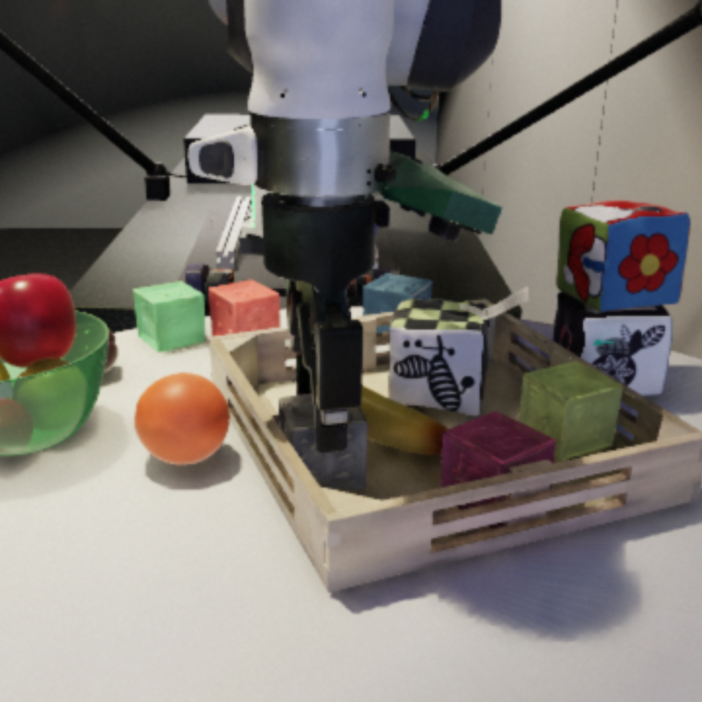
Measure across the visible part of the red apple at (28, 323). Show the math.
True span ≈ 6.8 cm
Endpoints: (15, 276), (39, 360)
Span in pixels = √((39 - 15)² + (360 - 276)²) = 87 px
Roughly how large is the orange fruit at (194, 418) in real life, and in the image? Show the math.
True span ≈ 6.9 cm
Endpoints: (135, 418), (229, 418)
Span in pixels = 229 - 135 = 94 px
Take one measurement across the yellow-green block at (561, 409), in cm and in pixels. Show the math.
True span ≈ 7.3 cm
Endpoints: (521, 406), (617, 415)
Span in pixels = √((617 - 521)² + (415 - 406)²) = 96 px
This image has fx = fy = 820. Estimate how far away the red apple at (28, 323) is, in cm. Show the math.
Distance from the camera = focal length × true span / span in pixels = 820 × 6.8 / 87 = 64.1 cm
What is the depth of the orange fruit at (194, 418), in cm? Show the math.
Distance from the camera = focal length × true span / span in pixels = 820 × 6.9 / 94 = 60.2 cm
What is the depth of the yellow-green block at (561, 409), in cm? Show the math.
Distance from the camera = focal length × true span / span in pixels = 820 × 7.3 / 96 = 62.4 cm
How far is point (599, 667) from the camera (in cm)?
43.6
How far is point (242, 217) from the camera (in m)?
1.312
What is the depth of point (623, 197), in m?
2.074
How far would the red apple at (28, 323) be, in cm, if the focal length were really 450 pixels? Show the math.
Distance from the camera = focal length × true span / span in pixels = 450 × 6.8 / 87 = 35.2 cm
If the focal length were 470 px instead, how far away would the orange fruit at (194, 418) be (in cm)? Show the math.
Distance from the camera = focal length × true span / span in pixels = 470 × 6.9 / 94 = 34.5 cm
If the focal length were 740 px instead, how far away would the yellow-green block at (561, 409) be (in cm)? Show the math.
Distance from the camera = focal length × true span / span in pixels = 740 × 7.3 / 96 = 56.3 cm
